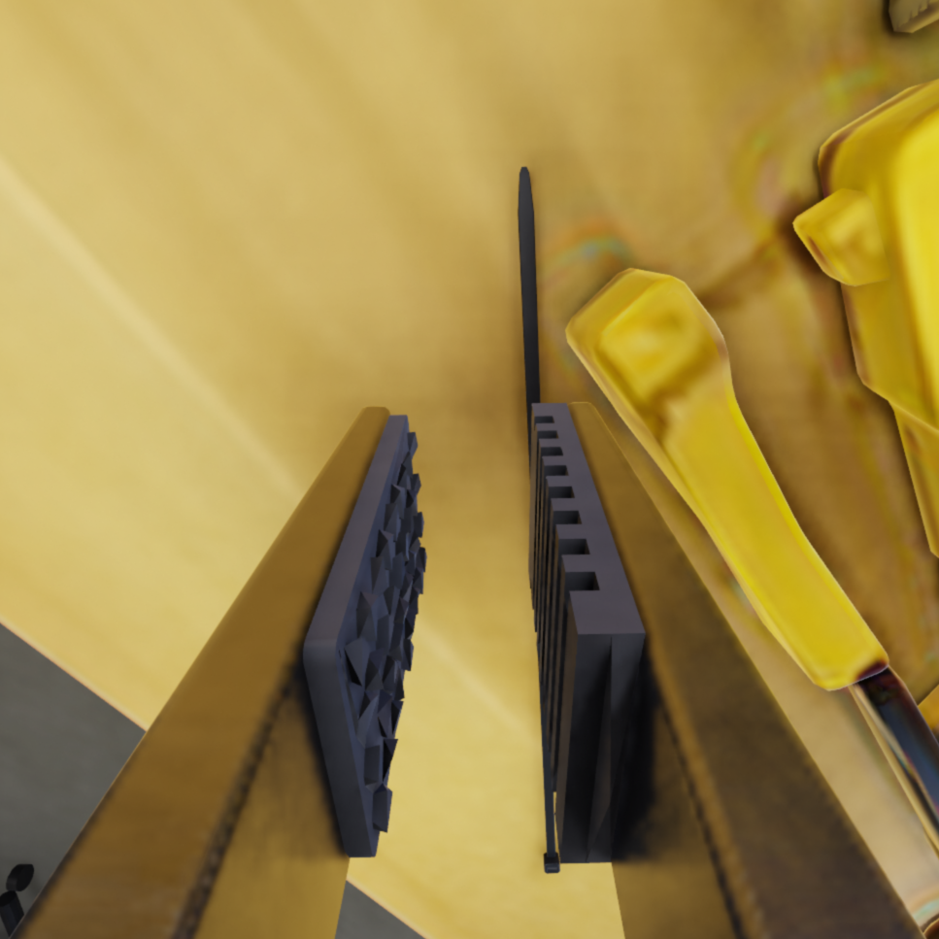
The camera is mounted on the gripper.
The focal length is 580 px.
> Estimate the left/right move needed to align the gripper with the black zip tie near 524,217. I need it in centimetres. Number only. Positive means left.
-0.8
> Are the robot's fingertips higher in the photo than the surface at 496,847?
yes
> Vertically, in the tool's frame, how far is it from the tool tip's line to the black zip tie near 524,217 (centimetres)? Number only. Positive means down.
-2.8
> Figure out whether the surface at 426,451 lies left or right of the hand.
left
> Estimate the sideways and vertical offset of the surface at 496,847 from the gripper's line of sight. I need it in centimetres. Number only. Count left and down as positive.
-0.3, 15.7
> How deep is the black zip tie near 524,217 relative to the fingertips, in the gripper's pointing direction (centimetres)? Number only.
4.7
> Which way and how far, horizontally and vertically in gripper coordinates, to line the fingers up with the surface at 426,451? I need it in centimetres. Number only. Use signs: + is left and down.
1.2, 1.7
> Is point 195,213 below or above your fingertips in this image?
above
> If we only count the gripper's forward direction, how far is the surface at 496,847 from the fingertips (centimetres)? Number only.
4.5
